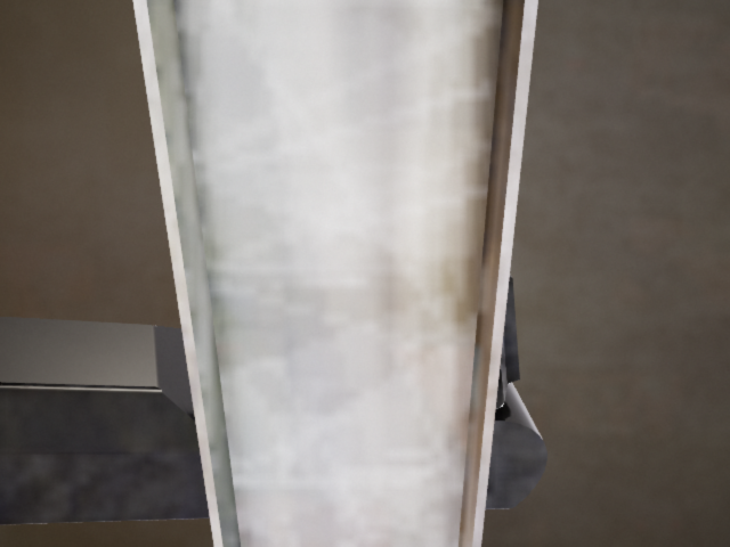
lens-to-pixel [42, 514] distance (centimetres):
37
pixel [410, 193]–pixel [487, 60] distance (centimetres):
3
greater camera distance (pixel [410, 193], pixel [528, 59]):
pixel [410, 193]
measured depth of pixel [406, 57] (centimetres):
13
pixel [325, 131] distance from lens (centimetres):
13
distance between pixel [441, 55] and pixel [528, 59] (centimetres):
2
